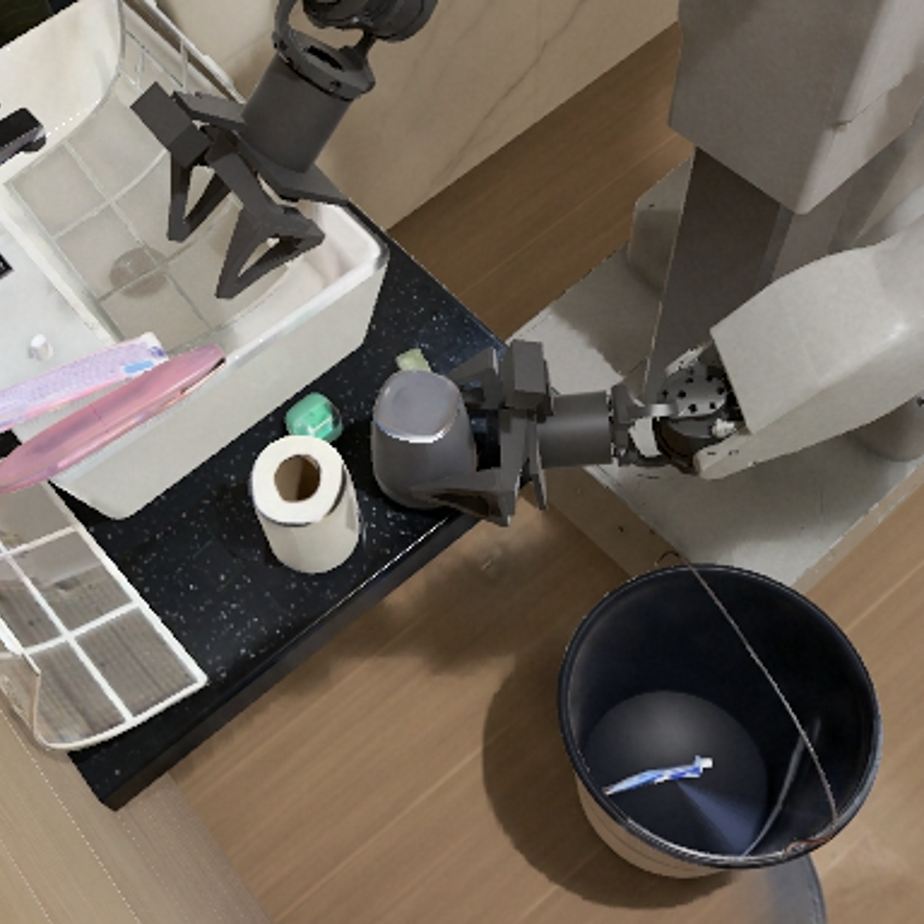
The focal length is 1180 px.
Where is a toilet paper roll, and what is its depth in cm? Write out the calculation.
Position in the image: (299, 516)
Endpoints: (262, 523), (353, 484)
Span in the image = √((353 − 262)² + (523 − 484)²) = 99 px
True span ≈ 7.4 cm
Distance from the camera = focal length × true span ÷ span in the image = 1180 × 7.4 ÷ 99 = 88.2 cm
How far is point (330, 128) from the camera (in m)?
0.743
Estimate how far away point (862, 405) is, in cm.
81.3
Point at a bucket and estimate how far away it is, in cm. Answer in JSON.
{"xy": [812, 768], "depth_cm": 142.8}
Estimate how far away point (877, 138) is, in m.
1.063
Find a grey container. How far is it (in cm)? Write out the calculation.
Position in the image: (405, 424)
Endpoints: (373, 439), (474, 439)
Span in the image = 474 − 373 = 101 px
True span ≈ 8.1 cm
Distance from the camera = focal length × true span ÷ span in the image = 1180 × 8.1 ÷ 101 = 94.6 cm
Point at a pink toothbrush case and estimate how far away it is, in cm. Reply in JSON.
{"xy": [184, 371], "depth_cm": 87.0}
